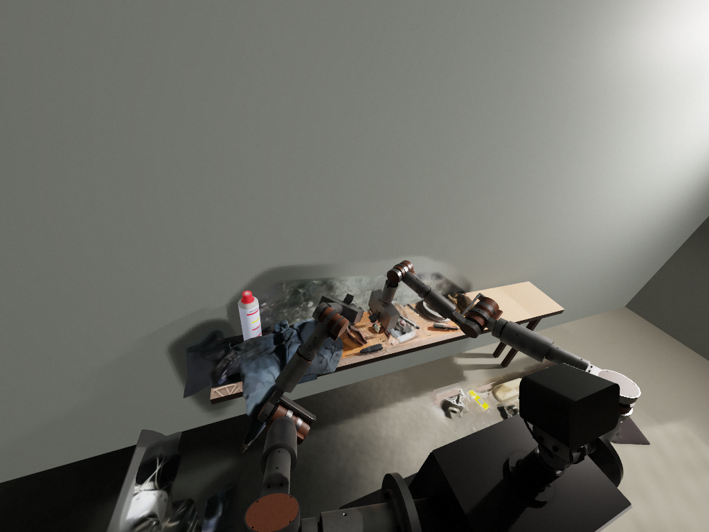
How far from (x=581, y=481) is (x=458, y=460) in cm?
21.8

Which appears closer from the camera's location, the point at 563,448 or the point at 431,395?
the point at 563,448

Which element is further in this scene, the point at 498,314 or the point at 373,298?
the point at 373,298

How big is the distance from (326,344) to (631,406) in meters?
0.900

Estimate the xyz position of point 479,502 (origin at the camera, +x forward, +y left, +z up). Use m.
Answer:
(0.436, -0.198, -0.375)

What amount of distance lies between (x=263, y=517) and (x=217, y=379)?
604mm

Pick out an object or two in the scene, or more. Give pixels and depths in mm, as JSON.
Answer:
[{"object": "white spray can", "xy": [252, 329], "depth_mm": 1005}, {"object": "dark grey rag", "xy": [212, 362], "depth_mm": 964}]

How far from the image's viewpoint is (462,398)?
1547 millimetres

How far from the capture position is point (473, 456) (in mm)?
490

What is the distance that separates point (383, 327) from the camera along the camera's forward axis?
1.101m

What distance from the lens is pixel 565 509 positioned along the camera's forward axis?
17.40 inches

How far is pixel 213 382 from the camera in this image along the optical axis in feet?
3.016

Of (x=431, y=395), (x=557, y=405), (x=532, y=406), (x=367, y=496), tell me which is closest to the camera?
(x=557, y=405)

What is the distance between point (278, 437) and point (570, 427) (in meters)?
0.541

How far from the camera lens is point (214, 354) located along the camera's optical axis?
1.001m

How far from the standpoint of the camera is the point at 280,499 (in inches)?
17.84

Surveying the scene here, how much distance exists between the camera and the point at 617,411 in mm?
386

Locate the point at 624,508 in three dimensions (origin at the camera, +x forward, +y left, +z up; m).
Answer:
(0.453, -0.446, -0.399)
